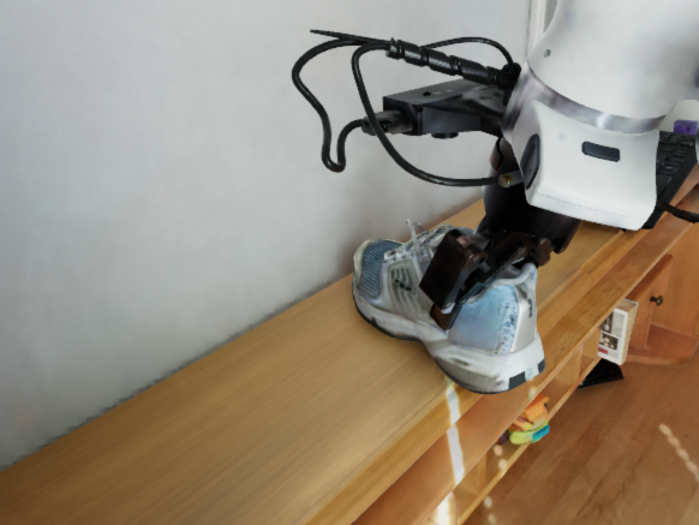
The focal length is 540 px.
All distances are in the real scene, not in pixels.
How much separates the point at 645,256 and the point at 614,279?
8.9 cm

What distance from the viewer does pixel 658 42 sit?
0.270 meters

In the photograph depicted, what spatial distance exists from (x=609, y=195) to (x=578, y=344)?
36.2 centimetres

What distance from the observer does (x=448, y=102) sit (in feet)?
1.199

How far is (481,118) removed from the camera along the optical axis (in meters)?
0.367

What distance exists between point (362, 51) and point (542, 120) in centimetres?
12.2

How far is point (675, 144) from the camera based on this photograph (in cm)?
95.7

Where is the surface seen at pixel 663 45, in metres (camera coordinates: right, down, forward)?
(0.155, -0.107, 0.270)

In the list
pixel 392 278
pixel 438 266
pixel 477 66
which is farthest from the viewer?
pixel 392 278

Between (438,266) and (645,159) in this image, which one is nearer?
(645,159)

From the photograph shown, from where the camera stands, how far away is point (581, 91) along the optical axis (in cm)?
29.7

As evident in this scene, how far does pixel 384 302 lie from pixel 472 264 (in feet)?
0.582

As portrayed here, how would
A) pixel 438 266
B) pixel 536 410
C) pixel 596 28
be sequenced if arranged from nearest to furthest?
pixel 596 28
pixel 438 266
pixel 536 410

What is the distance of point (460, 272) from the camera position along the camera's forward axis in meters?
0.377

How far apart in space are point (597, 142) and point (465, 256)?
0.109 m

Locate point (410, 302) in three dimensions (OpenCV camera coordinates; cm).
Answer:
(5.8, 3.8, 50.9)

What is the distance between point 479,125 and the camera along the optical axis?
1.213 feet

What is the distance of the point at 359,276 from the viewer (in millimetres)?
595

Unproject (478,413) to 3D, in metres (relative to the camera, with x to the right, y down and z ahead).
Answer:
(0.122, 0.142, 0.510)

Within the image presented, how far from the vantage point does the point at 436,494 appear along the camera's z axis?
17.43 inches

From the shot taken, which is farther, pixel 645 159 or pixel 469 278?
pixel 469 278

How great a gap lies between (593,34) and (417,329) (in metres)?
0.299

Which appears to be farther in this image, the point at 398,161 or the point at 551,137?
the point at 398,161
